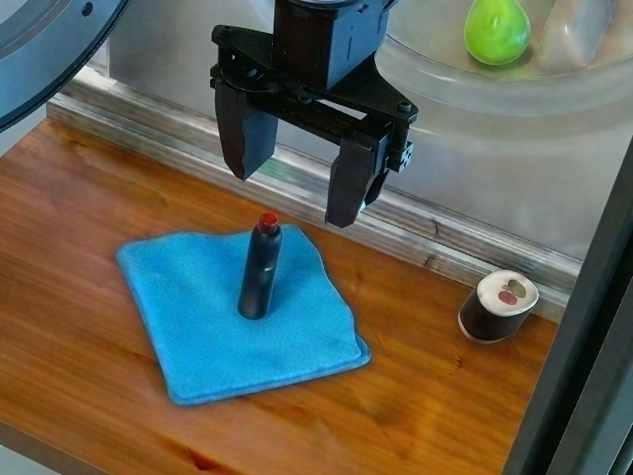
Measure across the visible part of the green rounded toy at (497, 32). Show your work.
Real span ≈ 3.5 cm
Endpoints: (464, 32), (530, 32)
Span in the image = 530 - 464 = 66 px
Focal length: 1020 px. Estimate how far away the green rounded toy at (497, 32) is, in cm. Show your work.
Depth = focal length * real span / span in the image = 1020 * 3.5 / 66 = 54.1 cm
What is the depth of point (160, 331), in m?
0.507
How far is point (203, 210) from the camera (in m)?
0.589
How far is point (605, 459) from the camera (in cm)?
17.2
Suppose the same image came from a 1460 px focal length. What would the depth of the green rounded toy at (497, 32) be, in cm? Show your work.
Depth = focal length * real span / span in the image = 1460 * 3.5 / 66 = 77.4 cm
